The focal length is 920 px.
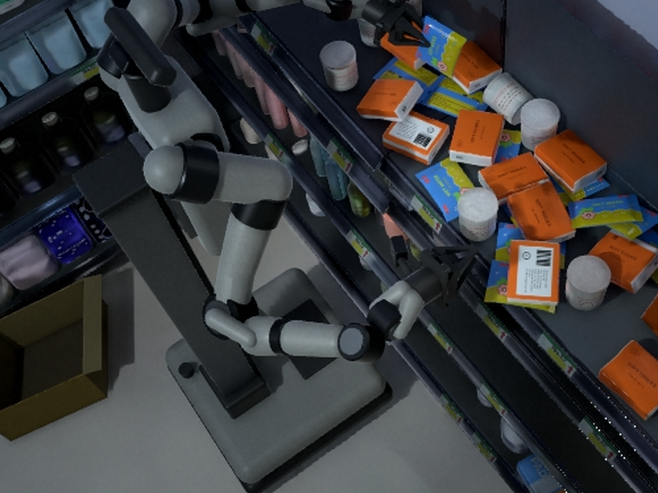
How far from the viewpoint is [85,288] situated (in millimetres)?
2765

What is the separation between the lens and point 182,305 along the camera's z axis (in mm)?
1982

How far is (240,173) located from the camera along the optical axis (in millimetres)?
1528

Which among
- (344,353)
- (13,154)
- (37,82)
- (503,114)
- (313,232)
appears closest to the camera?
(344,353)

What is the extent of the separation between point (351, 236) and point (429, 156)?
690 millimetres

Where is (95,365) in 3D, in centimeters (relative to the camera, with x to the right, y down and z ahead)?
(-66.6, 34.1, 265.1)

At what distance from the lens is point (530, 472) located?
2.29 metres

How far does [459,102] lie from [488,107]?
6.2 cm

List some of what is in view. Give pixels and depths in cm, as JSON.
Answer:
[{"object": "open cardboard carton", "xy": [27, 389], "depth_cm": 283.6}, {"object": "orange tissue pack", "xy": [505, 172], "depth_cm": 176.6}, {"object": "wipes packet", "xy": [497, 266], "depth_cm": 170.4}]

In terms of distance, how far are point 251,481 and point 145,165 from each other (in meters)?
1.22

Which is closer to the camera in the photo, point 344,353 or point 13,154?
point 344,353

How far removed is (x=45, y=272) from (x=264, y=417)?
0.84 m

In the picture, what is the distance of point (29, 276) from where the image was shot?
276.6cm

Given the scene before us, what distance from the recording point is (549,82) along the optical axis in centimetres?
175.4

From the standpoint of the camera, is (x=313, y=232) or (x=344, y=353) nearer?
(x=344, y=353)

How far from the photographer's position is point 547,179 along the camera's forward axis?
5.687ft

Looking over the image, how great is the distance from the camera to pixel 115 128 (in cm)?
266.3

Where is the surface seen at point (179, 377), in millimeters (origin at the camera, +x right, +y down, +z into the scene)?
(-416, 367, 2584)
